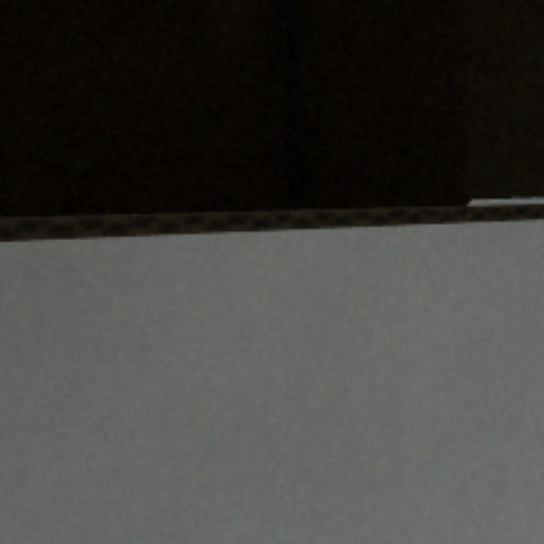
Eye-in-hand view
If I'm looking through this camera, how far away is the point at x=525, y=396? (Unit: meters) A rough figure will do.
0.60 m.

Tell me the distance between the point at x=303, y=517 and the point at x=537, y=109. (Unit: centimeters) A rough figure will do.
31 cm.

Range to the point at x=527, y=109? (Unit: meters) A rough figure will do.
0.26 m.

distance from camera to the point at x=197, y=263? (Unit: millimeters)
467 mm.

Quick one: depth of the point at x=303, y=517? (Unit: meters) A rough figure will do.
0.51 m.

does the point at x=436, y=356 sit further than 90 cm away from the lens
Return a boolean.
False

